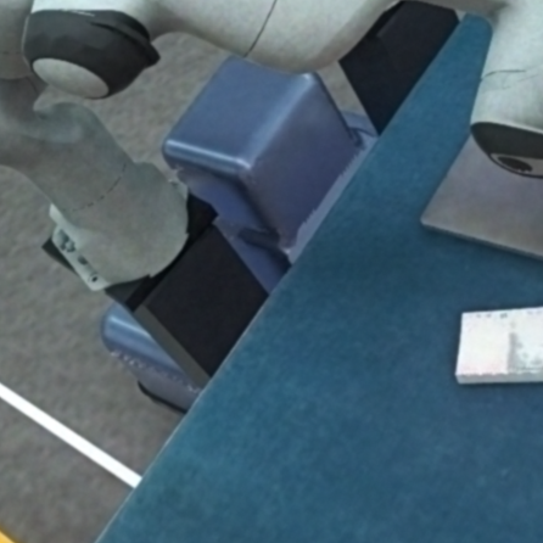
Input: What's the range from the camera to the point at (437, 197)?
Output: 1.32 meters
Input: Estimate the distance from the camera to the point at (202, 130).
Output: 1.57 meters
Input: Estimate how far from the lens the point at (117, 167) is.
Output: 1.36 meters
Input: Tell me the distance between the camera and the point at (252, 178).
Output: 1.51 meters
